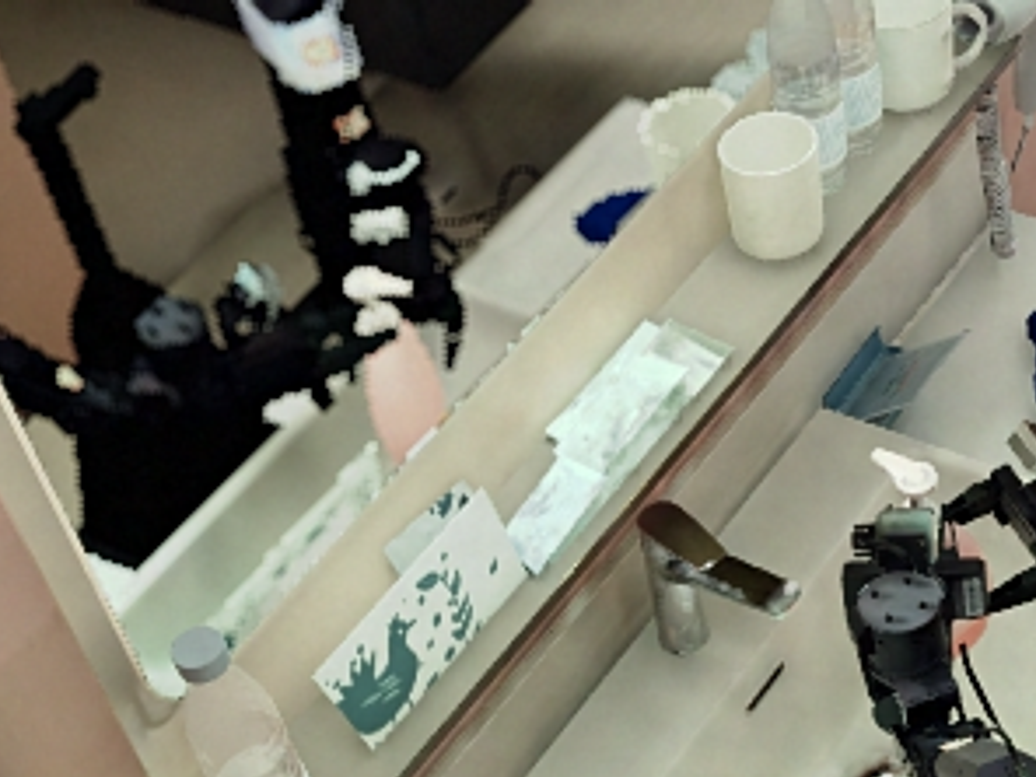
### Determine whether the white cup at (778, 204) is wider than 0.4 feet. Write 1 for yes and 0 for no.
0

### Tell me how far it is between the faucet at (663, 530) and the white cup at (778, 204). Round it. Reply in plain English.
The real-world distance between the faucet at (663, 530) and the white cup at (778, 204) is approximately 1 foot.

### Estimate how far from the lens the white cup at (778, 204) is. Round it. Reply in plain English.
The white cup at (778, 204) appears at a camera distance of 6 feet.

